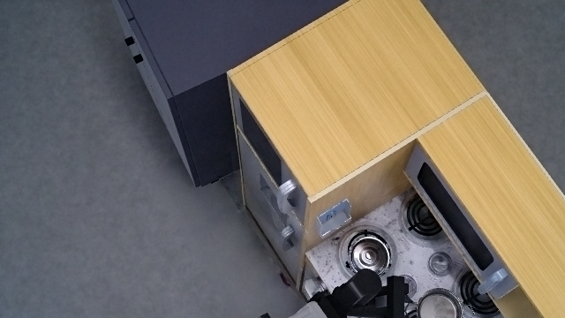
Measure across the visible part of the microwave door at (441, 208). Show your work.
Real span ≈ 30.9 cm
Endpoints: (408, 161), (503, 294)
Span in pixels = √((503 - 408)² + (294 - 161)²) = 163 px
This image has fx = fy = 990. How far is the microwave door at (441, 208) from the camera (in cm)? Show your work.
Depth = focal length · real span / span in pixels = 990 · 30.9 / 163 = 187.7 cm
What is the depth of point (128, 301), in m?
2.772
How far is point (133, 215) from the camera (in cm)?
284.3
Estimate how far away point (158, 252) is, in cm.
281.2
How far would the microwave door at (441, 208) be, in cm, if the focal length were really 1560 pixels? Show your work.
Depth = focal length · real span / span in pixels = 1560 · 30.9 / 163 = 295.7 cm
